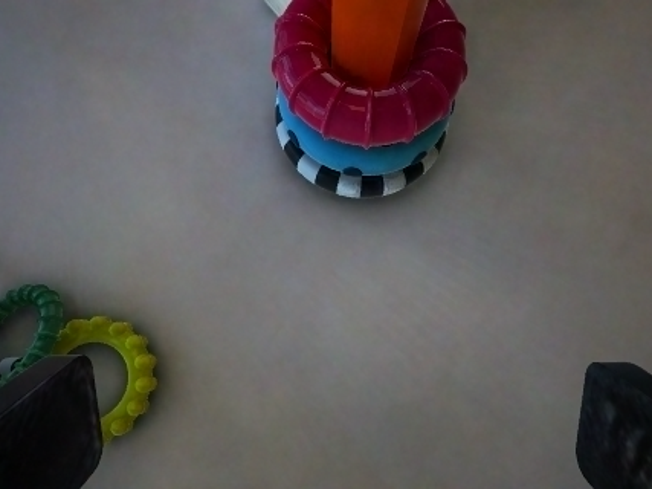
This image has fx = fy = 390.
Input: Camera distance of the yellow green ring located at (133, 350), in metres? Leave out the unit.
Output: 0.211
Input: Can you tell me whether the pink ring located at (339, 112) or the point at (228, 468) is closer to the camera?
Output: pink ring located at (339, 112)
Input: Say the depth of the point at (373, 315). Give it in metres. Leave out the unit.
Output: 0.227
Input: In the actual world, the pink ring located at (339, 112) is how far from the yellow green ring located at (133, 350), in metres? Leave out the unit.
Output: 0.164
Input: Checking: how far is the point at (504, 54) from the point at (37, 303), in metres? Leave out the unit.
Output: 0.325
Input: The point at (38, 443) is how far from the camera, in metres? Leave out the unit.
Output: 0.057
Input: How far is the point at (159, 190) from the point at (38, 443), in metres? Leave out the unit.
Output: 0.204
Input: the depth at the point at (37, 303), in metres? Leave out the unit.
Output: 0.208
